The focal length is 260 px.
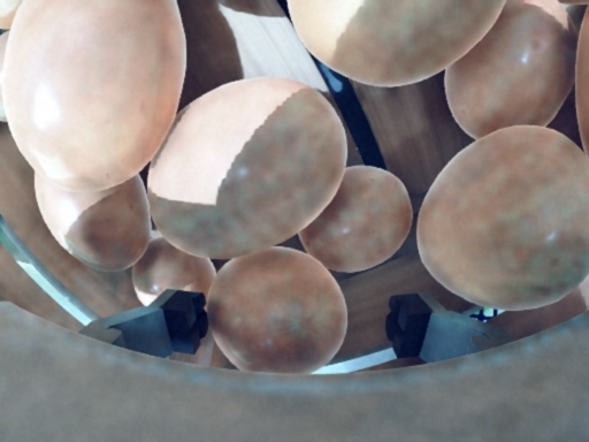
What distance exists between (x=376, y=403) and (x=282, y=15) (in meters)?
0.12

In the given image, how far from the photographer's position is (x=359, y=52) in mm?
50

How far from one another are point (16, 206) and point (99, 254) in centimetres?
5.7

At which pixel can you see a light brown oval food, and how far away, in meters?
(88, 124), 0.038 meters

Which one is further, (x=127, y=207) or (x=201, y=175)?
(x=127, y=207)

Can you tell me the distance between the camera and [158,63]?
46 millimetres

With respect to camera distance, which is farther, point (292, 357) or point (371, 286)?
point (371, 286)

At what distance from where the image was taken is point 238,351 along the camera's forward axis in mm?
69

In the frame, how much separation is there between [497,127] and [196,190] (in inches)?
3.73

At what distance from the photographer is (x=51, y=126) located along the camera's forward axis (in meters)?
0.03

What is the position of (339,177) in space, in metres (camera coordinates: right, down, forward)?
(0.012, -0.012, 0.069)

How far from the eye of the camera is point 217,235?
0.214ft

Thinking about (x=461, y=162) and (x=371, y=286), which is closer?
(x=461, y=162)

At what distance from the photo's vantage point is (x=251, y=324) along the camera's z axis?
6.6cm

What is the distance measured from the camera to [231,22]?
7.7 cm

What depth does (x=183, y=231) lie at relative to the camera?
0.07 metres

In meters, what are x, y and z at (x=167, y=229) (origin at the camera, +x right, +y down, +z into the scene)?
(-0.039, 0.003, 0.071)

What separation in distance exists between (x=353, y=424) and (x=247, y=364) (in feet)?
0.17
